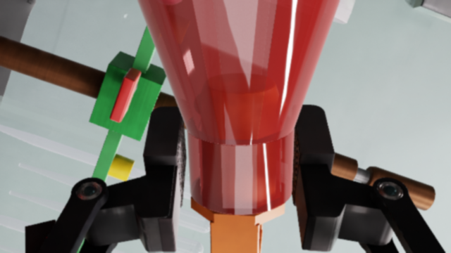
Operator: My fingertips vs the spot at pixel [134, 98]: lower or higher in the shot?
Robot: lower
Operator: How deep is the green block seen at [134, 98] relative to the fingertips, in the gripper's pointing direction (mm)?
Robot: 115 millimetres
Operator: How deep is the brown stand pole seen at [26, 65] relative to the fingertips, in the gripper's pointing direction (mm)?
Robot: 127 millimetres
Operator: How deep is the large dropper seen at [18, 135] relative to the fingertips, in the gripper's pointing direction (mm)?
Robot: 185 millimetres
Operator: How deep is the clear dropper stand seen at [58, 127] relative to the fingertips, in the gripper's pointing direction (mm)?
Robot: 179 millimetres
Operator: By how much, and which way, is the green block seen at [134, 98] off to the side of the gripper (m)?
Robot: left: 0.052 metres
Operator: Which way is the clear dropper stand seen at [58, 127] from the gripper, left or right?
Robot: left
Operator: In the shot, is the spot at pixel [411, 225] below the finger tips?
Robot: yes
